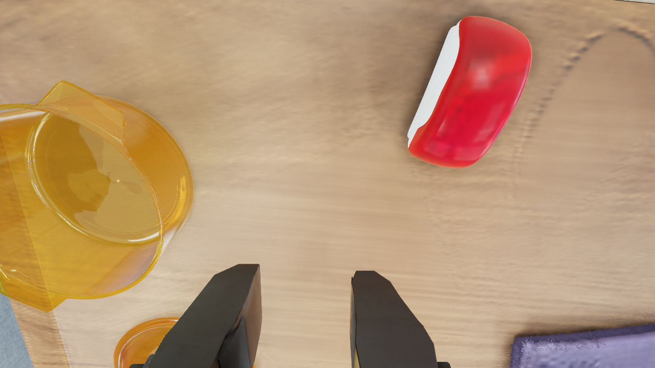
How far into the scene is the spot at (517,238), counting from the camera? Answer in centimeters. 17.5 centimeters
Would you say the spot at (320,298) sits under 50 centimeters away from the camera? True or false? True
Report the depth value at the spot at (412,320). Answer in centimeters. 8.2 centimeters
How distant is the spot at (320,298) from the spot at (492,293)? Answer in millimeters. 96 millimeters
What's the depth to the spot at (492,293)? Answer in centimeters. 18.9 centimeters
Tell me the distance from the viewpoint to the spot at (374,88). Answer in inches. 5.8 inches
